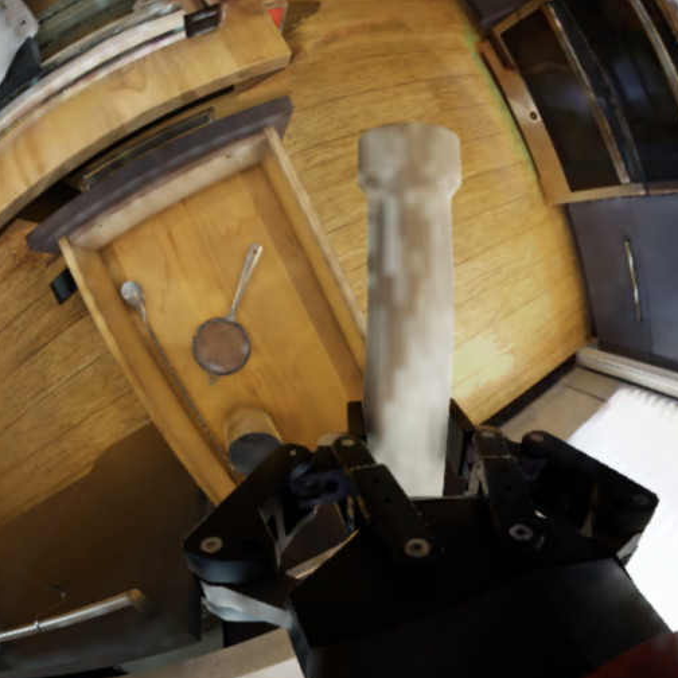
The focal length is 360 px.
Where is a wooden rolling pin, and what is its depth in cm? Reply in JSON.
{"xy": [416, 184], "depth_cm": 11.2}
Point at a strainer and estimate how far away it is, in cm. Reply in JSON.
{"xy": [230, 346], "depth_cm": 43.6}
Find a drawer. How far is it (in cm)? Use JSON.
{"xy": [618, 253], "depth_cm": 104.1}
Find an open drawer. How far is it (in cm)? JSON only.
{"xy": [201, 214], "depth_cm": 40.2}
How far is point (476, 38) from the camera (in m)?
0.99
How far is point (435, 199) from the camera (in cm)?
11.6
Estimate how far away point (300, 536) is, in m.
0.37
